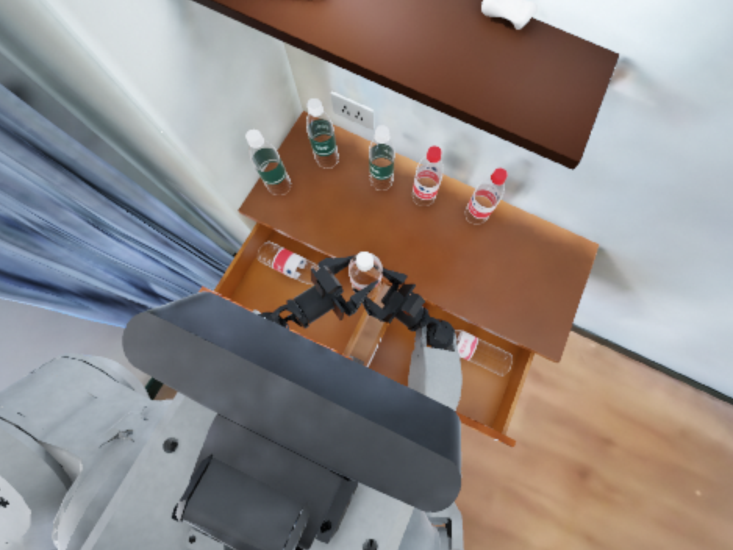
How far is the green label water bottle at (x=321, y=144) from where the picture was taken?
It's about 91.8 centimetres away.

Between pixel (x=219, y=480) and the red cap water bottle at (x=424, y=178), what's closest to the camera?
Pixel (x=219, y=480) is nearer the lens.

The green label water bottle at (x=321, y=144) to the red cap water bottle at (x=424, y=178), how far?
Looks like 26.5 centimetres.

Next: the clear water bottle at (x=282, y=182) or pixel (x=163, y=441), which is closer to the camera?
Pixel (x=163, y=441).

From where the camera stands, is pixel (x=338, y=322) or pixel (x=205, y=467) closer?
Pixel (x=205, y=467) sits closer.

